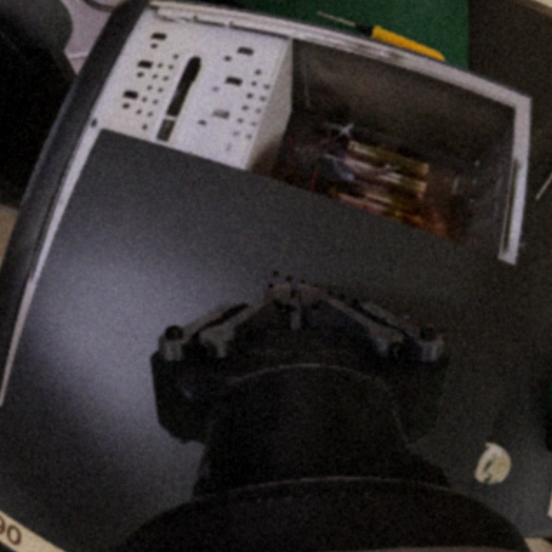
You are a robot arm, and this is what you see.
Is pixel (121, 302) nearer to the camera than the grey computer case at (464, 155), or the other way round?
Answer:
pixel (121, 302)
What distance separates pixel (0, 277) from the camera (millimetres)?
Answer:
266
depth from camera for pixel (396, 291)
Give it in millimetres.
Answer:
257
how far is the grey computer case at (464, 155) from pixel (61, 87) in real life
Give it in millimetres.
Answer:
483
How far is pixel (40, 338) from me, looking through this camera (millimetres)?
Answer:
259
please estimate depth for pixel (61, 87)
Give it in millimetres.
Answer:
418
